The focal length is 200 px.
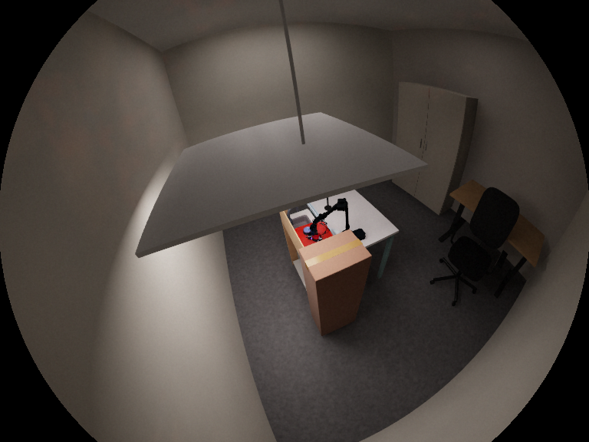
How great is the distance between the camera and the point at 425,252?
218.5cm

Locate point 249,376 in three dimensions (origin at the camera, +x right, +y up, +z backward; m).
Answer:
(-0.389, -1.348, -1.383)

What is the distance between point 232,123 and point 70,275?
2.593 metres

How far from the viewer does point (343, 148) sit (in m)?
0.803

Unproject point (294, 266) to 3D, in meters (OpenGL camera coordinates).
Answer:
(0.005, -0.540, -2.373)

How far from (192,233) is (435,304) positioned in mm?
2268

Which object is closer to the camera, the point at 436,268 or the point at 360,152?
the point at 360,152

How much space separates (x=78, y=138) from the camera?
1.301ft

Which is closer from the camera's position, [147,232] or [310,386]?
[147,232]

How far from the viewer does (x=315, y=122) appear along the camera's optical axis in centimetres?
117.9

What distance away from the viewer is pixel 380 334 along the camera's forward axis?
1.593 metres

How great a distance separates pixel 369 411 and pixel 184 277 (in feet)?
5.854

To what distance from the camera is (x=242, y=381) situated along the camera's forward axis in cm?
118.4

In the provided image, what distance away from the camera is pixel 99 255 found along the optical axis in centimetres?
45.4

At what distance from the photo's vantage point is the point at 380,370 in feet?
4.398

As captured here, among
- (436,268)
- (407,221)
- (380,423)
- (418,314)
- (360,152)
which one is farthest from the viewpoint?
(407,221)

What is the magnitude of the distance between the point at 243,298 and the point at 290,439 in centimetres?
156.8
